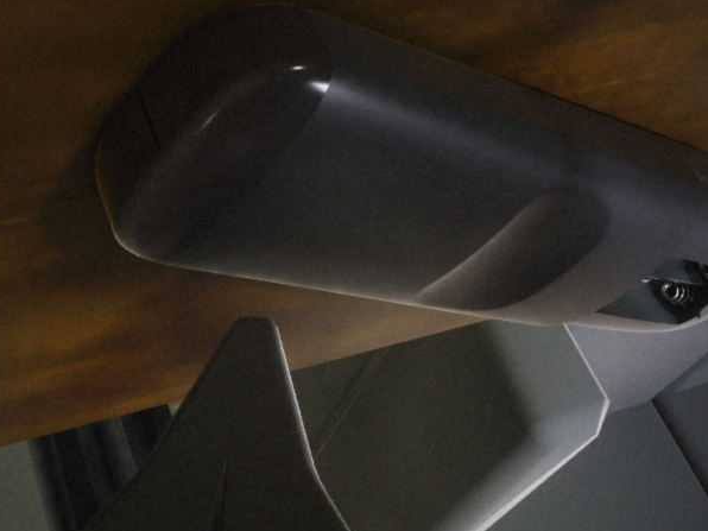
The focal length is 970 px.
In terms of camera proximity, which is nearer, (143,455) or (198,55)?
(198,55)

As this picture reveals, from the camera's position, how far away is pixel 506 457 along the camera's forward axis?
1317 millimetres

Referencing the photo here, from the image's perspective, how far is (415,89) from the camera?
0.443ft

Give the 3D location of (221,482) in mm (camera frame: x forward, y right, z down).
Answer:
(81, -11, 18)

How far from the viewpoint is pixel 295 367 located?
241 mm

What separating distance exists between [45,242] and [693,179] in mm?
129

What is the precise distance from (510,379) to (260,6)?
1193 millimetres

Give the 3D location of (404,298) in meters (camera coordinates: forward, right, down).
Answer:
(0.181, 0.009, 0.006)

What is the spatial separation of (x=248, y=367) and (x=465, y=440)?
1311 mm

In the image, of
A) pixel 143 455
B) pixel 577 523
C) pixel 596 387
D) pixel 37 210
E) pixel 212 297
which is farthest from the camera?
pixel 577 523

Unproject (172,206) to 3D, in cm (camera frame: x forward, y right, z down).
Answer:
(13.0, -2.5, -0.8)

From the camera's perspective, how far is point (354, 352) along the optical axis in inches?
9.77

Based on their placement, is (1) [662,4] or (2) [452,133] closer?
(2) [452,133]

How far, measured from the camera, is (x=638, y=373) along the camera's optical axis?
5.942ft

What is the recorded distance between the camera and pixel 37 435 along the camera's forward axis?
0.21m

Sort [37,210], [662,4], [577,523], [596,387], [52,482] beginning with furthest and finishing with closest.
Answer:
1. [577,523]
2. [596,387]
3. [52,482]
4. [662,4]
5. [37,210]

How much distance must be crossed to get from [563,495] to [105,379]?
1.77 m

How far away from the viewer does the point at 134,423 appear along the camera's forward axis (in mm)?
647

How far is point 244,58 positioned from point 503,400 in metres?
1.20

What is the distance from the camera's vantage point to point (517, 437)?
1.27 meters

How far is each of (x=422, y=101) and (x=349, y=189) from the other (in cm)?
1.6

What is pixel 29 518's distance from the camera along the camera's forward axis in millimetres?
601

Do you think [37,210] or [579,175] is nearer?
[37,210]
